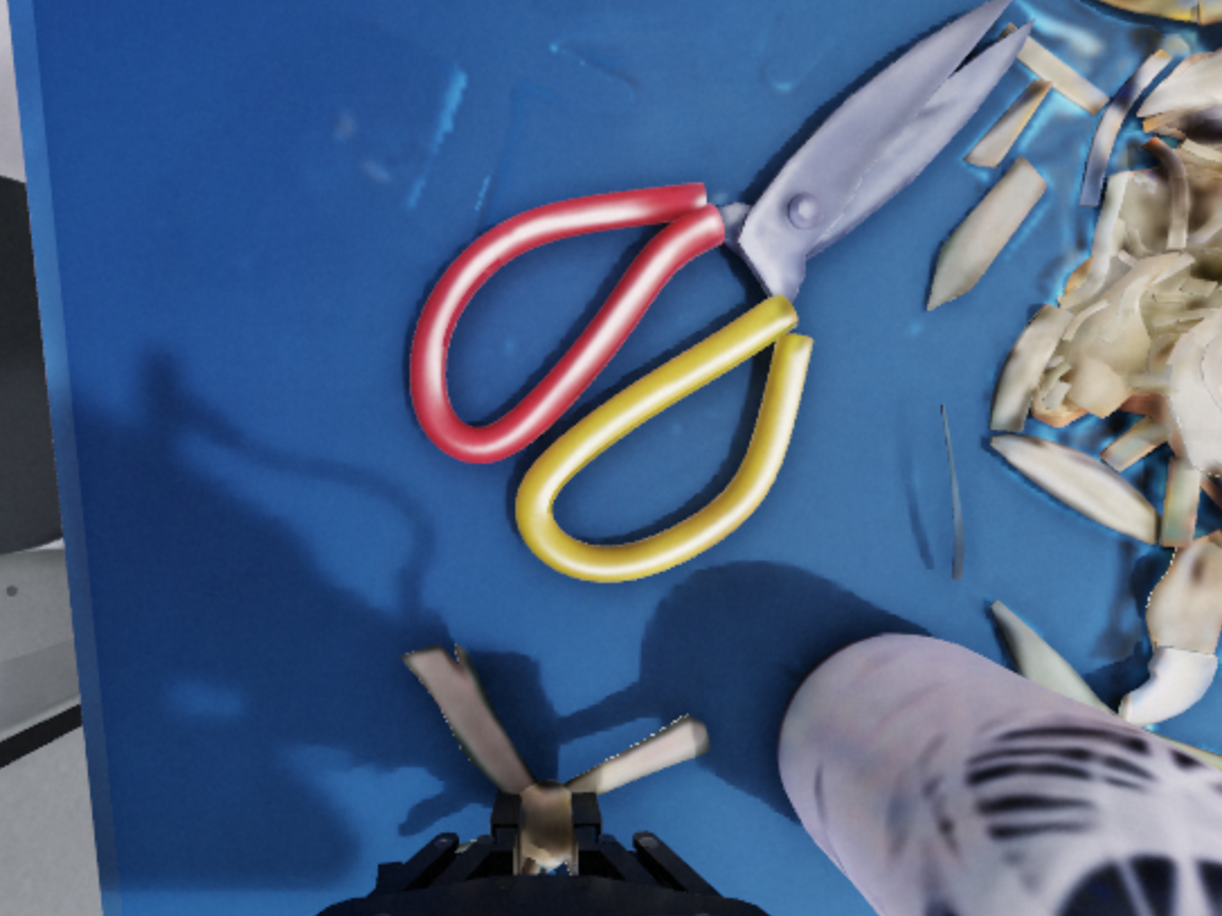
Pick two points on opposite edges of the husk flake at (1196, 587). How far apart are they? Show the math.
Real size ~ 3.9 cm
Opposite edges: (1172, 645), (1221, 531)
Size in the image = sqrt((1221 - 1172)**2 + (645 - 531)**2) = 124 px
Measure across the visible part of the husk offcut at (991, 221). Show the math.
Real size ~ 5.2 cm
Opposite edges: (927, 307), (1032, 167)
Size in the image = sqrt((1032 - 927)**2 + (307 - 167)**2) = 175 px
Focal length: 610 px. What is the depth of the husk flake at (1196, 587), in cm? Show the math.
Distance = focal length * real size / size in the image = 610 * 3.9 / 124 = 19.2 cm
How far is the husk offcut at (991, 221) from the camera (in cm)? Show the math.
Distance = focal length * real size / size in the image = 610 * 5.2 / 175 = 18.1 cm
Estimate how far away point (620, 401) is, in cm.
18.0
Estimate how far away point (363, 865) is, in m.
0.20
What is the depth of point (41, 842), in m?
0.37
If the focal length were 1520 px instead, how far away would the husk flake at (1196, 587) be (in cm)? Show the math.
Distance = focal length * real size / size in the image = 1520 * 3.9 / 124 = 47.8 cm
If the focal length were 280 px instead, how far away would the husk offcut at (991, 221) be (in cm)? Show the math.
Distance = focal length * real size / size in the image = 280 * 5.2 / 175 = 8.3 cm
